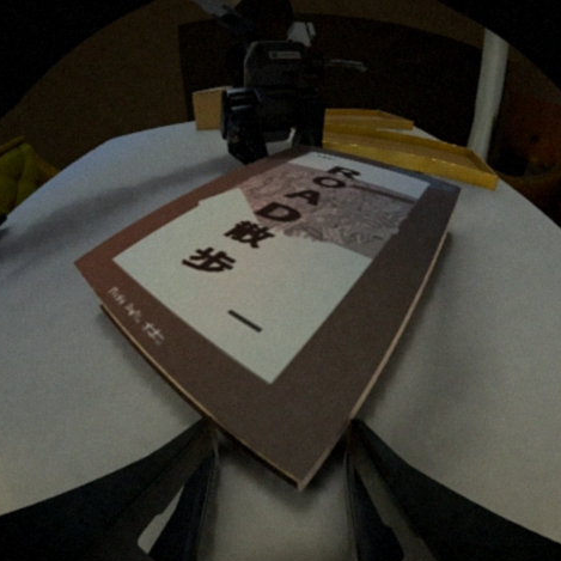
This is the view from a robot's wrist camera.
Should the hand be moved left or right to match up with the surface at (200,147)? Left
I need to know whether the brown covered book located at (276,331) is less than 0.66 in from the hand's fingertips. No
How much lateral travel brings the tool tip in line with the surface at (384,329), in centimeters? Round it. Right: 4 cm
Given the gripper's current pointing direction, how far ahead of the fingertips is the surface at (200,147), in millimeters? ~369 mm
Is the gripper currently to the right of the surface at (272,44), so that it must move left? Yes
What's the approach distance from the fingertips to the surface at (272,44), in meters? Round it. ~0.14 m
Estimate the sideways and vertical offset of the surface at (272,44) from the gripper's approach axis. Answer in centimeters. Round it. Left: 1 cm; up: 21 cm
